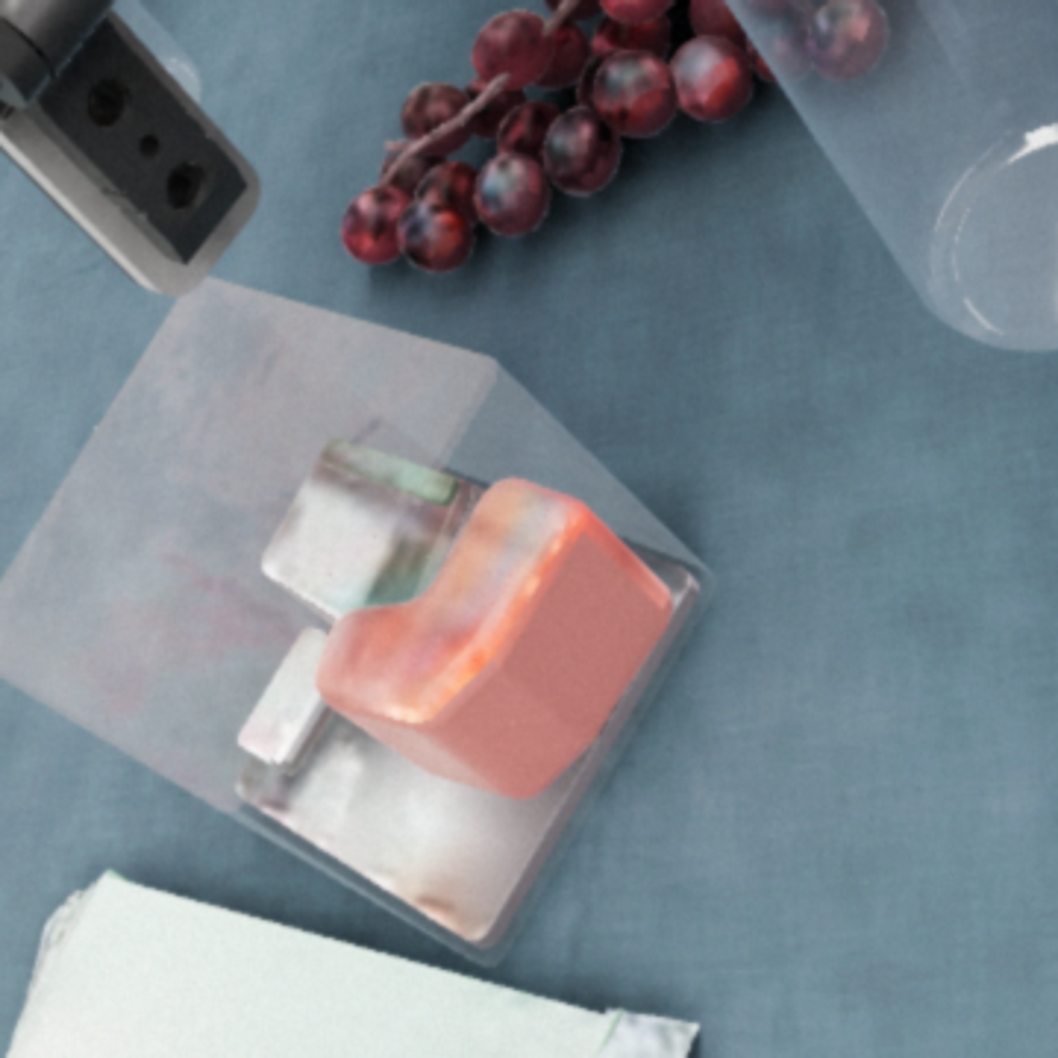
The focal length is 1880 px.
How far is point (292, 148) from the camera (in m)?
0.520
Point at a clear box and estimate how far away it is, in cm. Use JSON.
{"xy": [289, 583], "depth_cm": 31.7}
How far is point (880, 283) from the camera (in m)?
0.388
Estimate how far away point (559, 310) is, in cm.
43.6
